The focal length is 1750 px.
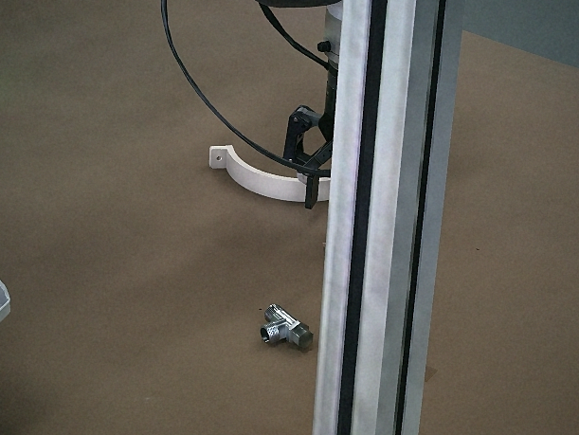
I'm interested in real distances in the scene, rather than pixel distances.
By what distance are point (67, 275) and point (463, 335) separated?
0.39 m

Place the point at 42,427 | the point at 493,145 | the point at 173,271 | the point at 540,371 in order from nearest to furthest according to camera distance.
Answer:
the point at 42,427 < the point at 540,371 < the point at 173,271 < the point at 493,145

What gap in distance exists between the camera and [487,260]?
1.76 meters

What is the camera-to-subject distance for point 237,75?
211.0 cm

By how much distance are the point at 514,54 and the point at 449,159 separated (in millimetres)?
312

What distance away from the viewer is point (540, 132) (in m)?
2.02

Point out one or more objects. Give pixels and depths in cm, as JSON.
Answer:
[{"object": "white half pipe clamp", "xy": [227, 154], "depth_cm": 188.8}, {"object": "silver metal connector", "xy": [298, 334], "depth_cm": 159.4}]

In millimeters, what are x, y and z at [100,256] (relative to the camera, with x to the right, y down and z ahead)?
(-187, 38, 1730)

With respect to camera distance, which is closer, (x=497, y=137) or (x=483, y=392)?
(x=483, y=392)

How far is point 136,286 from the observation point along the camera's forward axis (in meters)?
1.69

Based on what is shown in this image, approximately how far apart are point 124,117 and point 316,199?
0.31m

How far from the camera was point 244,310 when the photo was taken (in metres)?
1.66

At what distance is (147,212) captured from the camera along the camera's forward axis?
1.81 metres

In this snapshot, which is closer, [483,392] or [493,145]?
[483,392]

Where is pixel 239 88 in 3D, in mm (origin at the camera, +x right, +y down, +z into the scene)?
(-60, -153, 2079)

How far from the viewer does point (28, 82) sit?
206.2cm

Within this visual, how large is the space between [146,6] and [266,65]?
23.0cm

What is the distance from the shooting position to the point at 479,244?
5.867ft
